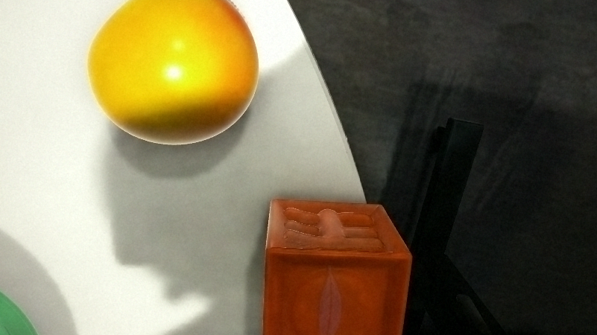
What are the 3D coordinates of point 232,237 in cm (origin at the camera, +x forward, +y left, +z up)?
(21.7, 3.2, -3.4)

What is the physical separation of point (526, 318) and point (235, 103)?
1.154 metres

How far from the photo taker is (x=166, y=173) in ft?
0.682

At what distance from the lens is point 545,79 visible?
93.7 cm

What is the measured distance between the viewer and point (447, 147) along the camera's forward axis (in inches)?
33.55

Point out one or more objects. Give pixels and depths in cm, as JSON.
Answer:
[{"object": "orange block", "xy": [358, 303], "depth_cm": 16.9}, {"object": "yellow fruit", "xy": [166, 59], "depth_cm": 13.9}]

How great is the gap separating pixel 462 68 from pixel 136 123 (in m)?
0.888

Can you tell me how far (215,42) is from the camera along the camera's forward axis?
0.145 metres

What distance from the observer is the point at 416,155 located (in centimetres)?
97.3

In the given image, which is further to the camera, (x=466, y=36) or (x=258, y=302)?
(x=466, y=36)

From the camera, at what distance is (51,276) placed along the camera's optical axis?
0.220m

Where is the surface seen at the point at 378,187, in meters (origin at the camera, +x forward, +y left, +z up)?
(0.991, -0.175, -0.045)

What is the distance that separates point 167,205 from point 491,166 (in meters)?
0.909

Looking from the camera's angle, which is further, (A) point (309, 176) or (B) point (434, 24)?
(B) point (434, 24)

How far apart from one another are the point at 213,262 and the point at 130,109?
0.099m

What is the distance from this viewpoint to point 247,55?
156 mm

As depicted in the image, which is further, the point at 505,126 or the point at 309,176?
the point at 505,126

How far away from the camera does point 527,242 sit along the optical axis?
1.032m
